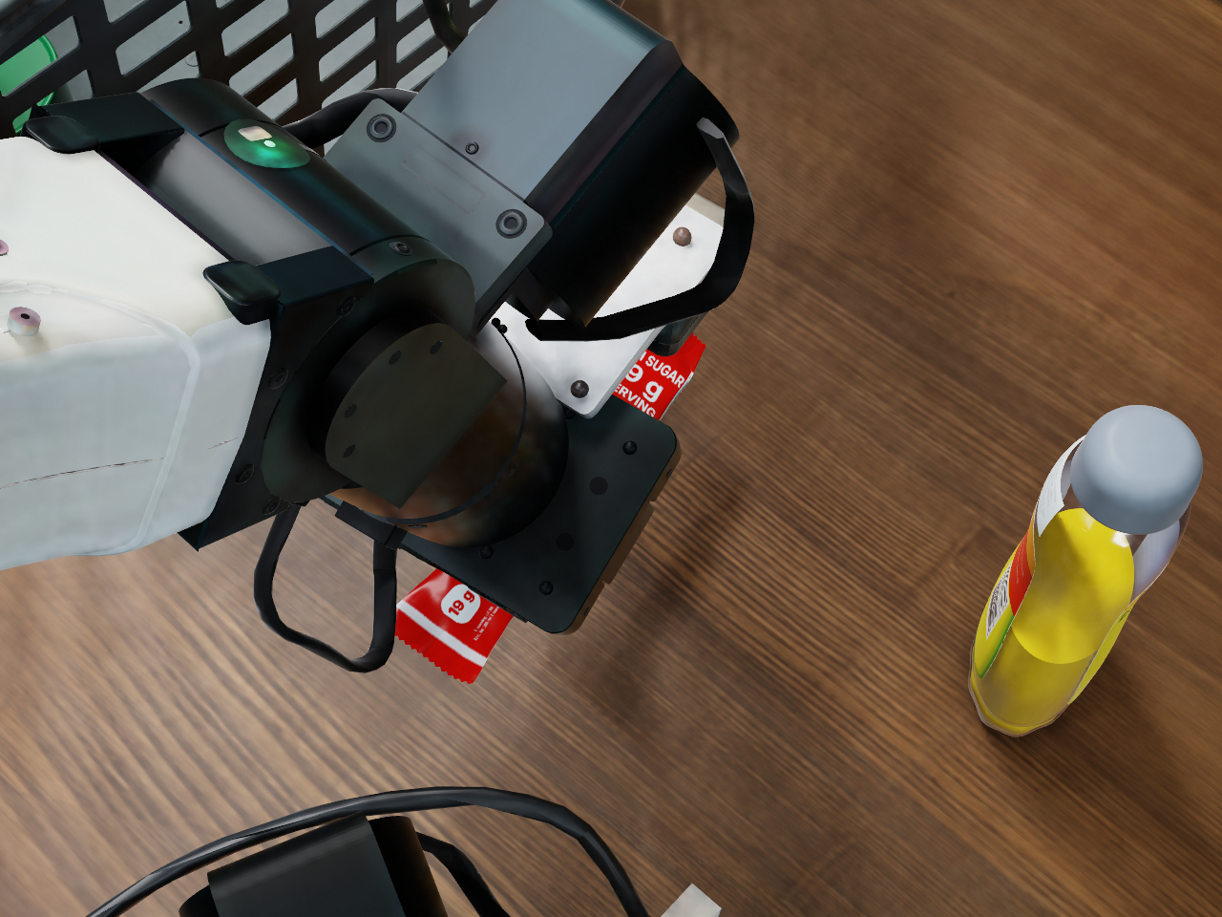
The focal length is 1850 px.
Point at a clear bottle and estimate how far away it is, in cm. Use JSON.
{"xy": [1042, 608], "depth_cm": 58.2}
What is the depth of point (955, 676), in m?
0.671
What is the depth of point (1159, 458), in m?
0.528
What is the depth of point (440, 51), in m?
0.772
